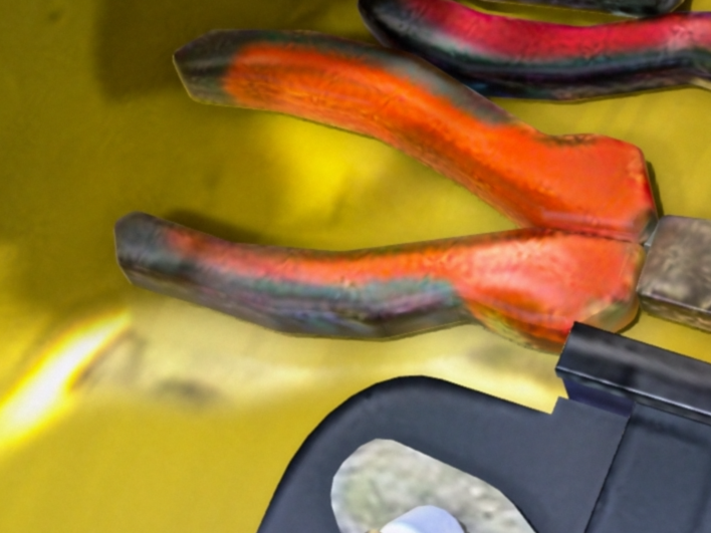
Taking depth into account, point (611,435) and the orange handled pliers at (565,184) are 0.13m apart.
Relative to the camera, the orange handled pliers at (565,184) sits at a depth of 0.48m.
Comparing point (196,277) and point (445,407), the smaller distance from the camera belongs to point (445,407).
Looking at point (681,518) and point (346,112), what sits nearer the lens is point (681,518).
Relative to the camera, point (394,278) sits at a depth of 0.48m.
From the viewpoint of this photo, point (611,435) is 0.36m away.
